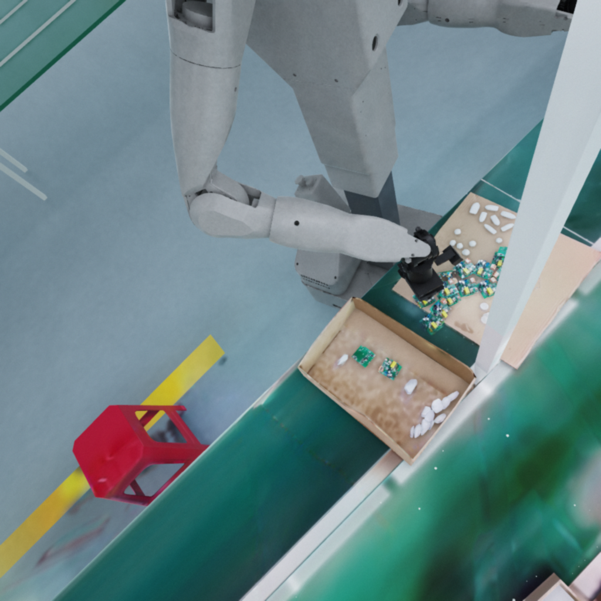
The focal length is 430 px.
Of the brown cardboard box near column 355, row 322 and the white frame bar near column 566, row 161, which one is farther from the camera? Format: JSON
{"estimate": "brown cardboard box"}
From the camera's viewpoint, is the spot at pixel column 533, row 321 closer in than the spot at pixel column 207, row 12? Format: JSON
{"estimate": false}
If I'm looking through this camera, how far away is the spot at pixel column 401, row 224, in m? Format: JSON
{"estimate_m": 1.835}
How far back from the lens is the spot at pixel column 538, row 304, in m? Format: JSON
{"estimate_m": 1.074}
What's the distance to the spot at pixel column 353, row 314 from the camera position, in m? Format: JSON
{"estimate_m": 1.213}
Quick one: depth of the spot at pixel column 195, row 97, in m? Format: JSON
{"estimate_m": 0.685}
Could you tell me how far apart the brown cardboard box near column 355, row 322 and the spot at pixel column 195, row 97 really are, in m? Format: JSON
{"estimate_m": 0.724}
